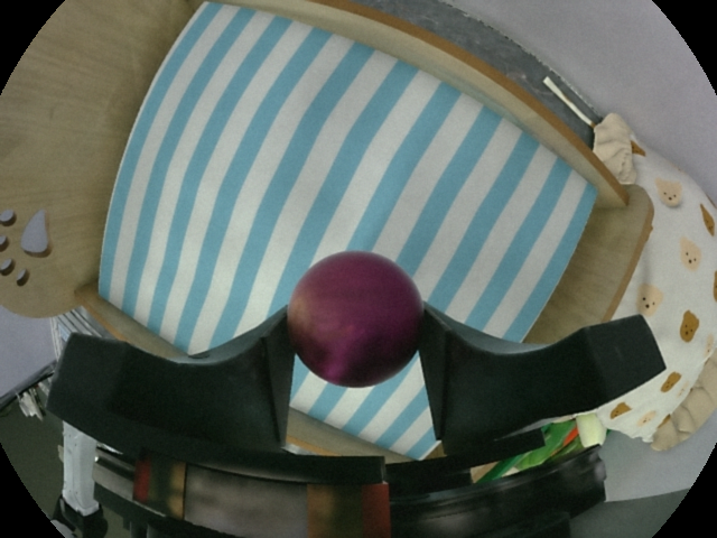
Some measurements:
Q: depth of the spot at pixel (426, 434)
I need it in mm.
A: I'd estimate 243 millimetres.
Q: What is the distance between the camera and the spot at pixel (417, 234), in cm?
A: It's about 21.0 centimetres away.
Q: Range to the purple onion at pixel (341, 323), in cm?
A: The purple onion at pixel (341, 323) sits about 10.1 centimetres away.
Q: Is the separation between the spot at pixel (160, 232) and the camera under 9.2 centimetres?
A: No
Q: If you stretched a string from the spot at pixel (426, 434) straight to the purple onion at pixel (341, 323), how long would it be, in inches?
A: Approximately 8.7 inches.
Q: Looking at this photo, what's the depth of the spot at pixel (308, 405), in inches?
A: I'd say 9.7 inches.
